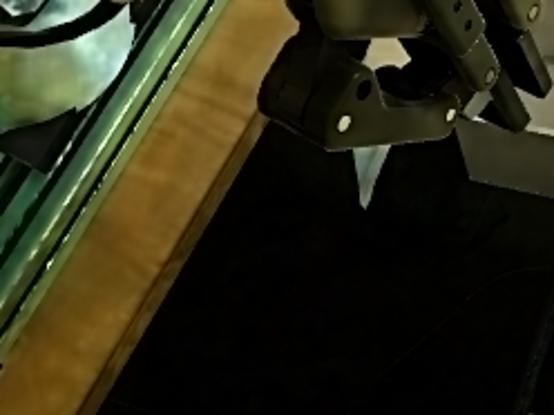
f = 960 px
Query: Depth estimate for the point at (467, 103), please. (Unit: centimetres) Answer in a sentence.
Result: The camera is 29.2 cm from the point at (467, 103).
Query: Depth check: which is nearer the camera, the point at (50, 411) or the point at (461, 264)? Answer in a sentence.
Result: The closer one is the point at (50, 411).
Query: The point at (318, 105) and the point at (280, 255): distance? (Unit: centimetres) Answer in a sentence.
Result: My estimate is 127.8 cm.
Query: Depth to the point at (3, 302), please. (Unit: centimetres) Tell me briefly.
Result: Roughly 65.4 cm from the viewpoint.
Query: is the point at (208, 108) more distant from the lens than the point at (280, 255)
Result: no
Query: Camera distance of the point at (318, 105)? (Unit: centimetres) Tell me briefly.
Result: About 24.3 cm.
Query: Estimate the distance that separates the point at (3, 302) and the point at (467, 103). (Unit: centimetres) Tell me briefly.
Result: roughly 44.5 cm
